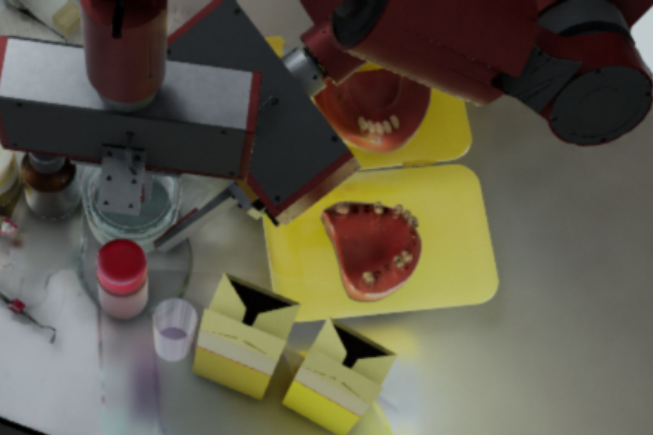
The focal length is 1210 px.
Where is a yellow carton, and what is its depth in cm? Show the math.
Location: (344, 378)
Edge pixels: (304, 359), (374, 398)
Apparent size = sqrt((374 - 304)^2 + (398 - 359)^2) = 80 px
True size ≈ 5.2 cm
Distance = focal length * true size / apparent size = 1210 * 5.2 / 80 = 78.7 cm
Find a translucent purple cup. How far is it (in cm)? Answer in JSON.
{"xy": [178, 311], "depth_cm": 87.4}
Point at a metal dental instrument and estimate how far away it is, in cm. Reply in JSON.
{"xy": [15, 302], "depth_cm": 89.3}
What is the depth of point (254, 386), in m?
0.874
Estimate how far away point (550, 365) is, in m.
0.940
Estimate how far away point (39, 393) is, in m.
0.886
